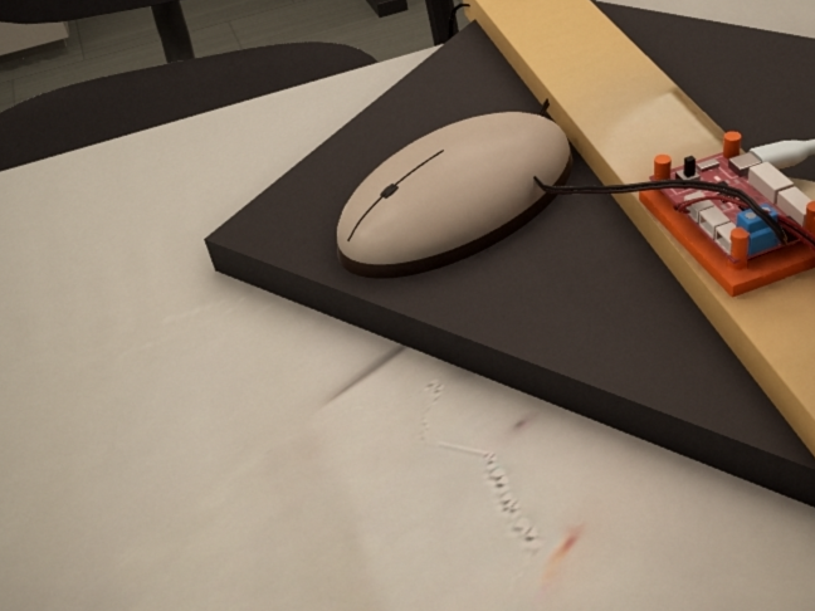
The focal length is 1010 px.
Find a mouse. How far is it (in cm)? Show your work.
Location: (444, 180)
Endpoints: (337, 251), (566, 137)
Apparent size = √((566 − 337)² + (251 − 137)²) = 256 px
Physical size ≈ 10.8 cm
Distance from the camera = focal length × physical size ÷ apparent size = 1010 × 10.8 ÷ 256 = 42.6 cm
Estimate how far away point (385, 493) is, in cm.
33.4
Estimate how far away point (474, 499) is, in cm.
32.8
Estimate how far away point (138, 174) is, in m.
0.499
